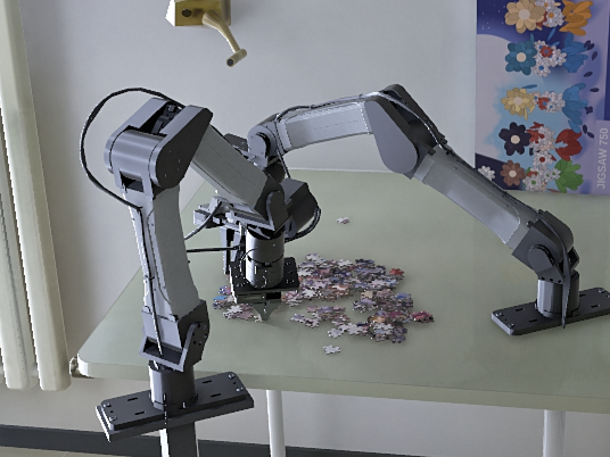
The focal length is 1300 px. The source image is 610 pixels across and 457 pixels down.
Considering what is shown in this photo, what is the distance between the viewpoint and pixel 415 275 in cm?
217.4

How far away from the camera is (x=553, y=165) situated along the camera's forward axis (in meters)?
2.45

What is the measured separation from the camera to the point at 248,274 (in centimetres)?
196.1

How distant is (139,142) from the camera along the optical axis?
5.409ft

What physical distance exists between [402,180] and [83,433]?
1.01 meters

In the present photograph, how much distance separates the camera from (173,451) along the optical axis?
1840 millimetres

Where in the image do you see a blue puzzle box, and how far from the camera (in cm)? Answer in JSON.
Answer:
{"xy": [524, 138], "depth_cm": 244.1}

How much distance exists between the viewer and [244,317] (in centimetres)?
205.5

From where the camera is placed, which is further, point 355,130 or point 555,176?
point 555,176

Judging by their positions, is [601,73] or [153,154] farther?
[601,73]

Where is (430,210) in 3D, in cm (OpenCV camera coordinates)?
(23.4, -3.3, 241.6)

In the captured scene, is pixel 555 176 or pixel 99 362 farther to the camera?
pixel 555 176

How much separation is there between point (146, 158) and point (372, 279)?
2.066ft

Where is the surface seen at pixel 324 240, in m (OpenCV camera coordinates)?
(0.036, 0.021, 2.317)

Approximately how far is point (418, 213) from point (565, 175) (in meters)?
0.29

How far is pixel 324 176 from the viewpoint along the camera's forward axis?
259.2 centimetres

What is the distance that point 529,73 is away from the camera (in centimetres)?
239.0

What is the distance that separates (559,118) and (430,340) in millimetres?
640
